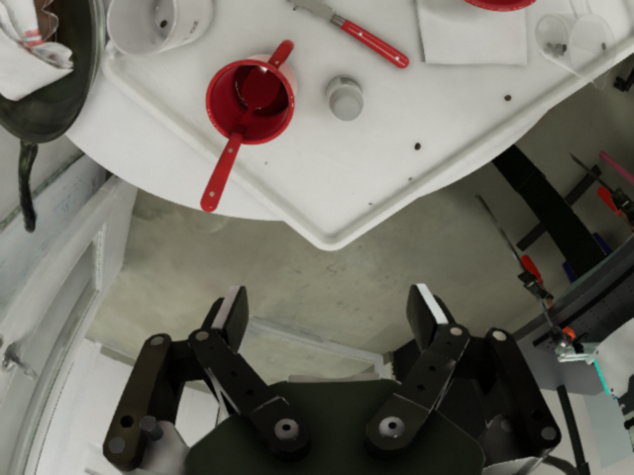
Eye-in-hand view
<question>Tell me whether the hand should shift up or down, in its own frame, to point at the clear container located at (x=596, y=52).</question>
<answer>up</answer>
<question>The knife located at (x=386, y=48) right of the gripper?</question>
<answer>yes</answer>
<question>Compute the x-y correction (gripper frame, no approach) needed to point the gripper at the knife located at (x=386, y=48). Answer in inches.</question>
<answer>right 2.8 in / up 6.6 in</answer>
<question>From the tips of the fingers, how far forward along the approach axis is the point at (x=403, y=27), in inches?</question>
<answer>roughly 8.1 in</answer>
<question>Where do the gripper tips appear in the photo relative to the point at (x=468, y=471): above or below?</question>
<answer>above</answer>
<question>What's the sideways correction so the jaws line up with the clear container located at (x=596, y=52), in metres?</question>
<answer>right 0.329 m</answer>
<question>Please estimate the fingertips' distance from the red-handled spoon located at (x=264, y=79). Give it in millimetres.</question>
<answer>roughly 267 mm</answer>
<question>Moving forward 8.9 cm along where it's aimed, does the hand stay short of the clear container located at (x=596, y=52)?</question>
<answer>yes</answer>
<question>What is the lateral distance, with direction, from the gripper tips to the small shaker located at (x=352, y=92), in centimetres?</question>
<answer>right 2.9 cm</answer>
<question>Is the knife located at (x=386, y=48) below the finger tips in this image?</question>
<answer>no</answer>
